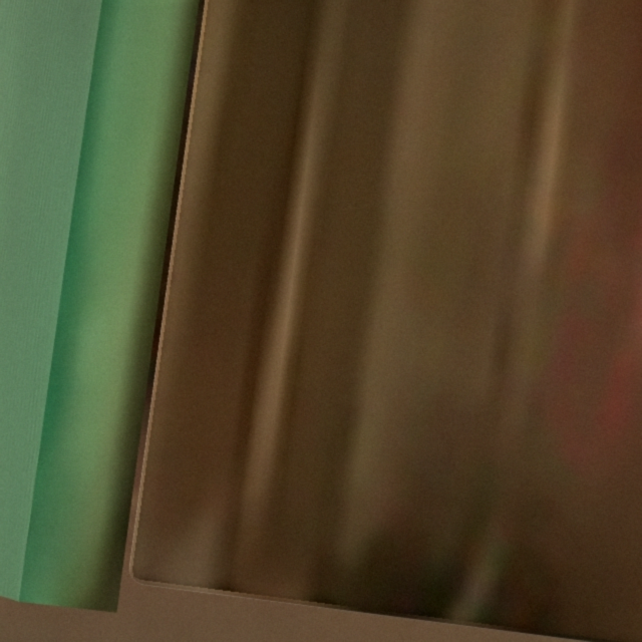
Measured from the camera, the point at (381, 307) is 57.3 cm away.
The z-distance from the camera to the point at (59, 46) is 65.3 cm.
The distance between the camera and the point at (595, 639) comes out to 56.3 cm.
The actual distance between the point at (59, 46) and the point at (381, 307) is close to 13.6 cm.
